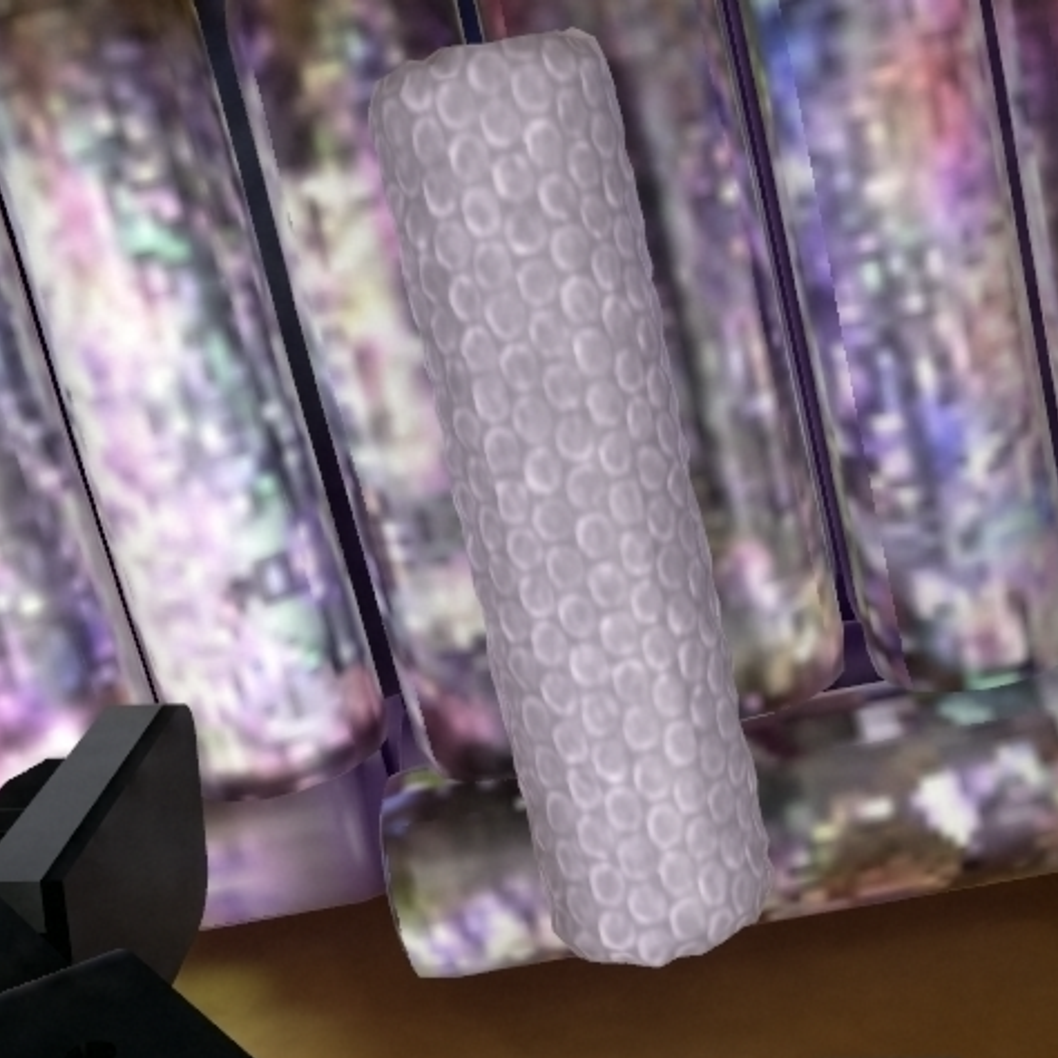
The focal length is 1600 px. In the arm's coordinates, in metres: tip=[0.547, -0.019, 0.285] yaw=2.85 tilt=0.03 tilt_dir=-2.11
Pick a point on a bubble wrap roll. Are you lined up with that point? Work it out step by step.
Bubble wrap roll: pixel (583, 342)
Spot straight below the gripper: (605, 378)
Offset right in the picture: about -0.006 m
Offset up in the picture: about 0.010 m
Picture right, in the arm's axes = (cos(yaw), sin(yaw)) = (cos(2.85), sin(2.85)) = (-0.958, 0.287)
Picture up, in the arm's axes = (-sin(yaw), cos(yaw)) = (-0.287, -0.958)
Move = offset right * picture right + offset up * picture up = -0.006 * (-0.958, 0.287) + 0.010 * (-0.287, -0.958) = (0.003, -0.011) m
New position = tip + move = (0.547, -0.019) + (0.003, -0.011) = (0.550, -0.030) m
Length of the move = sqrt(0.003^2 + (-0.011)^2) = 0.011 m
Lined up (within 0.02 m)? 0.011 < 0.02, so yes
